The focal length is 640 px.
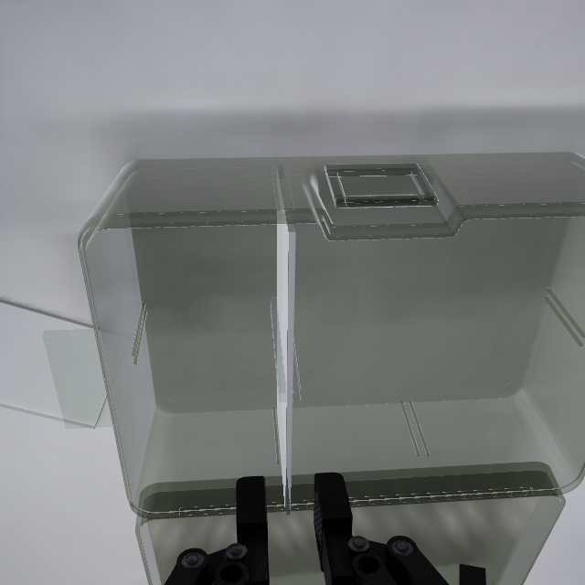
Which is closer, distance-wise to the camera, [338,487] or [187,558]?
[187,558]

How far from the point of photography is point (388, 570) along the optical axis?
151mm

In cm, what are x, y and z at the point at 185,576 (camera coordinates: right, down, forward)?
(-2.4, 6.4, 14.4)

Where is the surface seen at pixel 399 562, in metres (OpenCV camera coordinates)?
(0.025, 0.063, 0.148)

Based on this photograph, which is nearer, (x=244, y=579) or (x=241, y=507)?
(x=244, y=579)

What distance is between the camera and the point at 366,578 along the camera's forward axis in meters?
0.143

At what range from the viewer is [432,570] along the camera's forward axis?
14.5 centimetres

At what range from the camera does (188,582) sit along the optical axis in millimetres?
142

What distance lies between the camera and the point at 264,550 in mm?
154

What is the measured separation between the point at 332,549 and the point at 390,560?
14 mm

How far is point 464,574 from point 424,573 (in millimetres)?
10

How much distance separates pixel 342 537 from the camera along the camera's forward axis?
0.158 meters

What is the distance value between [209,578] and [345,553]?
0.108 ft

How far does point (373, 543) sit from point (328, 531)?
0.012m

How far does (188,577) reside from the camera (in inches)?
5.65

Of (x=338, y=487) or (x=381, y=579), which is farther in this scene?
(x=338, y=487)

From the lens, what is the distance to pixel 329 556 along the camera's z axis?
15.3 centimetres
